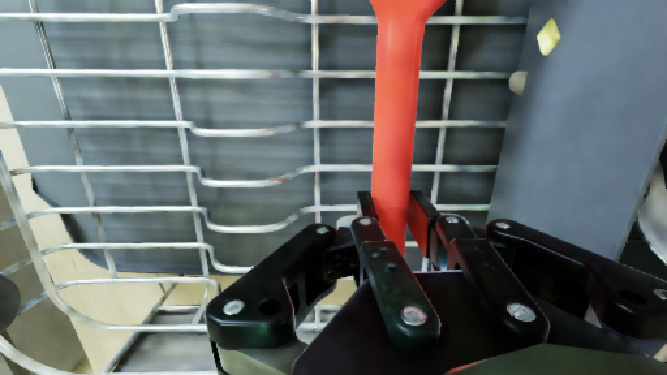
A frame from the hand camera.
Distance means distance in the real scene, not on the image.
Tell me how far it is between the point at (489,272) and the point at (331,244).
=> Measured in 3D, the distance from the point at (489,272) to the point at (331,244) is 5.4 cm.
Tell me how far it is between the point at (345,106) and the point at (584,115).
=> Measured in 3D, the distance from the point at (345,106) to the point at (584,115) is 13.2 cm.
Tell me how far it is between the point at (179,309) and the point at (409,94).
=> Measured in 3D, the distance from the point at (179,309) to the point at (409,94) is 22.9 cm.
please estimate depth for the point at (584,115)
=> The camera depth at the point at (584,115) is 13.2 cm.
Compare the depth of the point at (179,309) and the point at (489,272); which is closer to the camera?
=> Between the point at (179,309) and the point at (489,272), the one closer to the camera is the point at (489,272).
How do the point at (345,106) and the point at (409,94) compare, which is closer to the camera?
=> Of the point at (345,106) and the point at (409,94), the lower depth value goes to the point at (409,94).
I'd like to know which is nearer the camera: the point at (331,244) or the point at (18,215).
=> Between the point at (18,215) and the point at (331,244), the nearer to the camera turns out to be the point at (331,244).
